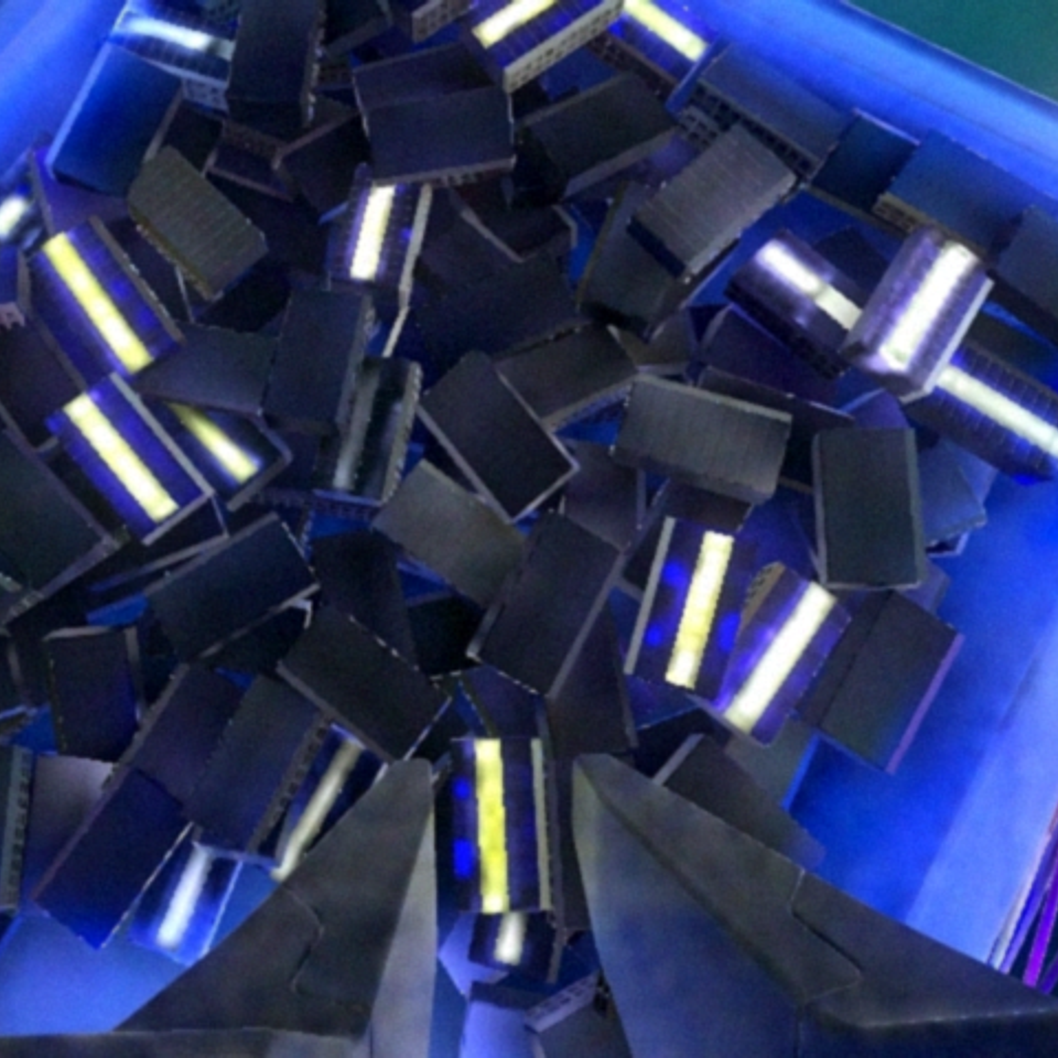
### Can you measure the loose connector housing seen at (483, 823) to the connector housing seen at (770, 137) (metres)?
It's about 0.105 m.

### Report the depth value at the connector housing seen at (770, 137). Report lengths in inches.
Close to 5.1 in.

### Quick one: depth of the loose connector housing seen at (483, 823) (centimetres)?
11.4 cm, roughly.

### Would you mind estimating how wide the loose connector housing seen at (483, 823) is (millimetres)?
Looks like 12 mm.

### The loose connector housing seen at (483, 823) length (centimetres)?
2.2 cm, roughly.

